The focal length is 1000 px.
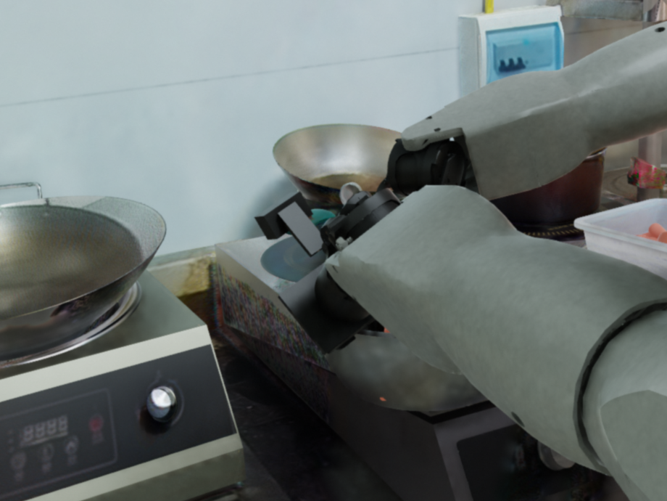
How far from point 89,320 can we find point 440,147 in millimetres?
464

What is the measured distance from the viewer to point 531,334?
0.499m

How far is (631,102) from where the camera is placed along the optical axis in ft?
3.249

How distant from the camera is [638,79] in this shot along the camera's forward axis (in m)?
0.987

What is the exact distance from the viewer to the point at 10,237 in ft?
4.546

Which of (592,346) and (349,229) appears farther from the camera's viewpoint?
(349,229)

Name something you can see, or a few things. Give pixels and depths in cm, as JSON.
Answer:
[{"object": "cooker knob", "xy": [157, 406], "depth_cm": 110.3}]

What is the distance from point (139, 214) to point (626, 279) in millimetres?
950

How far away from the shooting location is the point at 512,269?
0.542 m

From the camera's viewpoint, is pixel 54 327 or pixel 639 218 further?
pixel 639 218

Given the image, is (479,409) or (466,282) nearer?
(466,282)

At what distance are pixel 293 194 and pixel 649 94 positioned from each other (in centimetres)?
37.5

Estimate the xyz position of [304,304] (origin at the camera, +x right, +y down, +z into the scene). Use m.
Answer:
(-0.025, 0.047, 0.867)

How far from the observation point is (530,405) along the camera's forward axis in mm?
499

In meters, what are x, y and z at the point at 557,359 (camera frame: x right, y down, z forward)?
(0.107, 0.052, 0.480)

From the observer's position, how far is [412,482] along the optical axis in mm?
1047

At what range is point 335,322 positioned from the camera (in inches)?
34.13

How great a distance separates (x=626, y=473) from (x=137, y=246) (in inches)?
38.88
